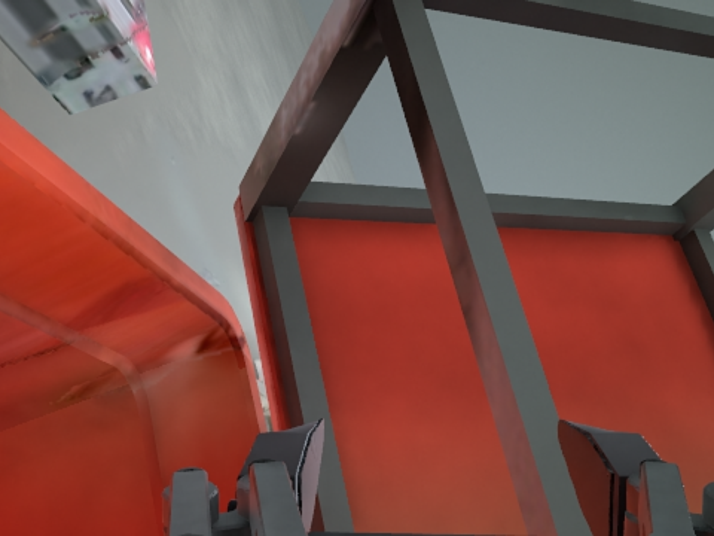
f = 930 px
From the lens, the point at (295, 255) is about 54.9 centimetres away.
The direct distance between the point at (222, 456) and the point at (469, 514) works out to 16.6 centimetres.
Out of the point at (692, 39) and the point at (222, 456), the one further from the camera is the point at (222, 456).
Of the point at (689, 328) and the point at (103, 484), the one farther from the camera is the point at (689, 328).
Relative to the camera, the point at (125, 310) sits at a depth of 53.5 centimetres.
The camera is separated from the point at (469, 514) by 52.6 centimetres.
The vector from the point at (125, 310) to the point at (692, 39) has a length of 35.4 centimetres.
